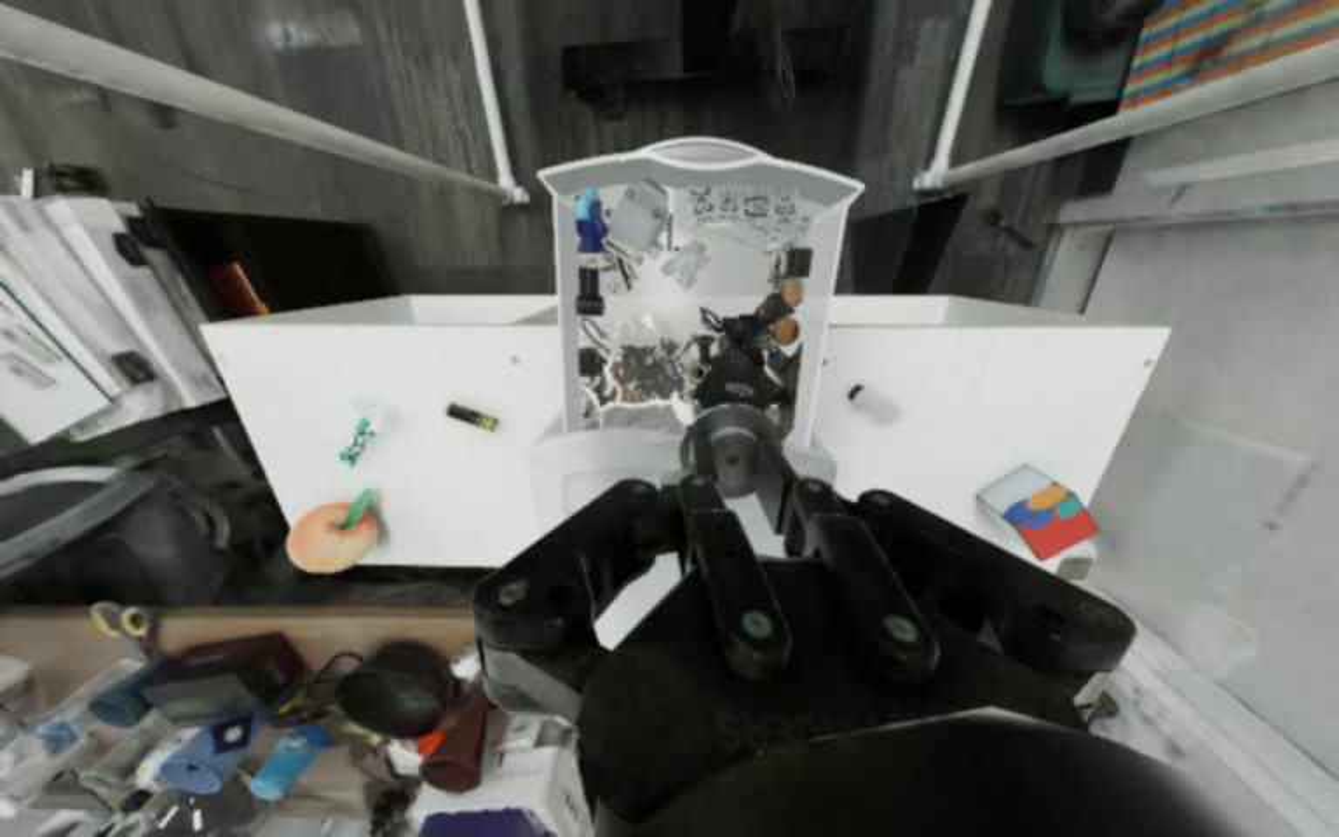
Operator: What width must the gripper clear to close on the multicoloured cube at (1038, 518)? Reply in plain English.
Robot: Maybe 70mm.
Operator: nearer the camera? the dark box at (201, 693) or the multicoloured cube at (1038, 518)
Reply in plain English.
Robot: That would be the multicoloured cube.
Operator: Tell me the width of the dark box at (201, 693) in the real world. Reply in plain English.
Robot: Something like 115mm.
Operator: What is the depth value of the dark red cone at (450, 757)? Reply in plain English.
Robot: I'd say 553mm.
